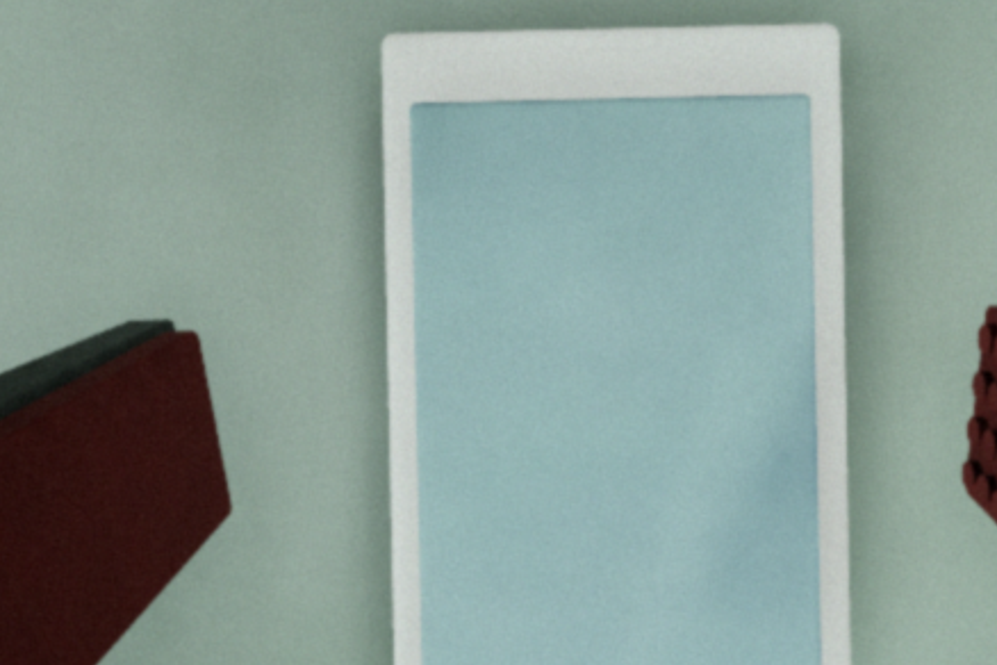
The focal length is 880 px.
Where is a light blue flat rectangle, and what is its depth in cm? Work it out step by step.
Location: (561, 331)
Edge pixels: (416, 405), (816, 398)
Size in the image = sqrt((816 - 416)^2 + (405 - 398)^2) = 400 px
Real size ≈ 5.5 cm
Depth = focal length * real size / size in the image = 880 * 5.5 / 400 = 12.1 cm
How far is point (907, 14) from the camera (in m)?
0.15
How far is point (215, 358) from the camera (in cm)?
15.0
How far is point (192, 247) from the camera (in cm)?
15.0
